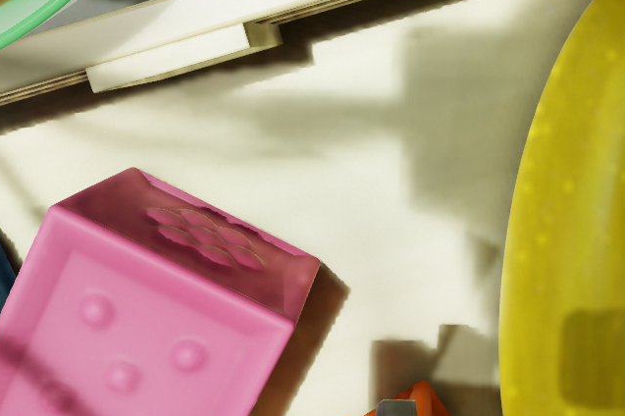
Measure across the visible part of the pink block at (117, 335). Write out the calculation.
Real span ≈ 5.4 cm
Opposite edges: (12, 287), (257, 400)
Span in the image = √((257 - 12)² + (400 - 287)²) = 270 px
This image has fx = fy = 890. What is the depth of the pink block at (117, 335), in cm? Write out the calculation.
Distance = focal length · real span / span in the image = 890 · 5.4 / 270 = 17.8 cm
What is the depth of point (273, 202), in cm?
22.6
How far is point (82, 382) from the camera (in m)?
0.184
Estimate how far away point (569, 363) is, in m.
0.199
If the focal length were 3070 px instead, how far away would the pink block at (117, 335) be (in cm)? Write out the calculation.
Distance = focal length · real span / span in the image = 3070 · 5.4 / 270 = 61.4 cm
